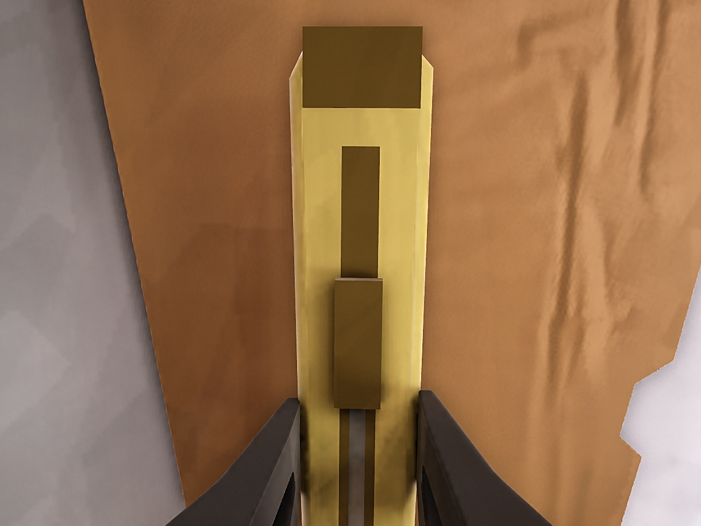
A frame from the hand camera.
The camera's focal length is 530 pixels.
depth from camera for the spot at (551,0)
127 mm.
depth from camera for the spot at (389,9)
127 mm.
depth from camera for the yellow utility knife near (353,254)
101 mm.
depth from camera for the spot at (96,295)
149 mm.
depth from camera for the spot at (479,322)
136 mm.
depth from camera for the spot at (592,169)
131 mm.
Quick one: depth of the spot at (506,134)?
130 mm.
